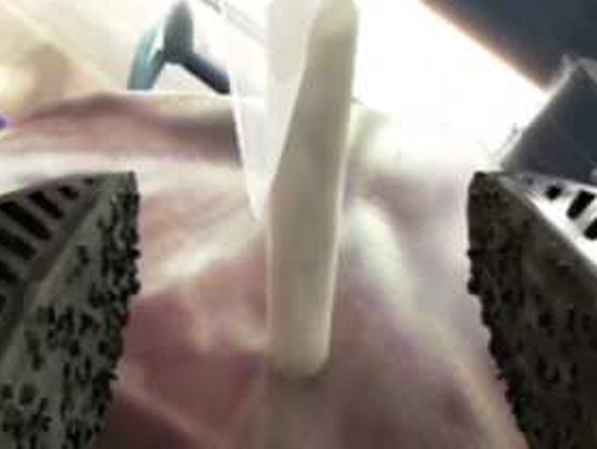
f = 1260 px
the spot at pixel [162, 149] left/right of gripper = left
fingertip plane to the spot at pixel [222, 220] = 0.03 m
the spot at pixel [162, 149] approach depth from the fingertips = 0.05 m
